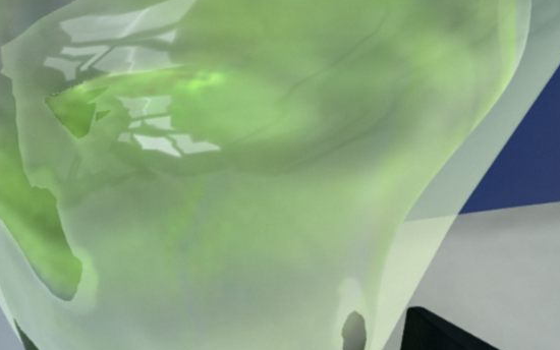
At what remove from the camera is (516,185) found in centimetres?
19.2

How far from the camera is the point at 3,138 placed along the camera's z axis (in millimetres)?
47

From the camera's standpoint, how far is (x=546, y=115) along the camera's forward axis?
0.169 meters

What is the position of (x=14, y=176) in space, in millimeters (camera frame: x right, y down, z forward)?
(-27, 0, 50)

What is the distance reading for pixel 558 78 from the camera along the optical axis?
0.523 ft

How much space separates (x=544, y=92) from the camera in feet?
0.530

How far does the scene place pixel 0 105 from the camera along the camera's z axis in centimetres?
4.4

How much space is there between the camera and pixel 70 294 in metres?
0.064

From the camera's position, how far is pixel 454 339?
9.9 cm

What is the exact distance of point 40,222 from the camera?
54 millimetres
